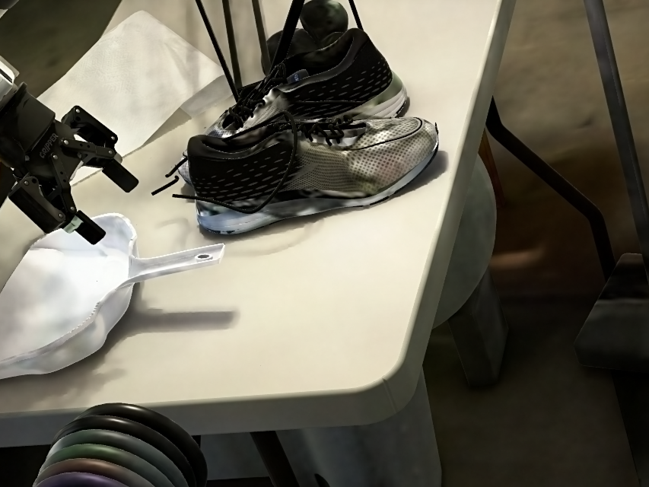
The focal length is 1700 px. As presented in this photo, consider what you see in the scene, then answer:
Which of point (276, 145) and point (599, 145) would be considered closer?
point (276, 145)

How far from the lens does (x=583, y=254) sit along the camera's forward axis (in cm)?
312.1

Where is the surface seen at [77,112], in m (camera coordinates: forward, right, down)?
(1.804, -0.262, -0.139)

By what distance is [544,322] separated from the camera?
3.01 metres

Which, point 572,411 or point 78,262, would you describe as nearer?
point 78,262

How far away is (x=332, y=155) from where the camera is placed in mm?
1886

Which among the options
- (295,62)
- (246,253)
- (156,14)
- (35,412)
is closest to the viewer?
(35,412)

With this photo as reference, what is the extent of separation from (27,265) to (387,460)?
2.365ft

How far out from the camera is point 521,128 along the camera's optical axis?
350.8cm

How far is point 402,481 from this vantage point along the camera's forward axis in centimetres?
254.3

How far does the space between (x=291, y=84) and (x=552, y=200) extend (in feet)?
4.54

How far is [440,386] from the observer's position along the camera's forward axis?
2.96m

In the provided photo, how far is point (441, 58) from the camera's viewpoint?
6.943ft

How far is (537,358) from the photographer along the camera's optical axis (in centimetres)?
293.6

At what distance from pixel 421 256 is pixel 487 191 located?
3.113 ft

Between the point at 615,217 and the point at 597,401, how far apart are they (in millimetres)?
492

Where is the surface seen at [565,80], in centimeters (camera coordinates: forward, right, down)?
(360.1, 50.9, -34.5)
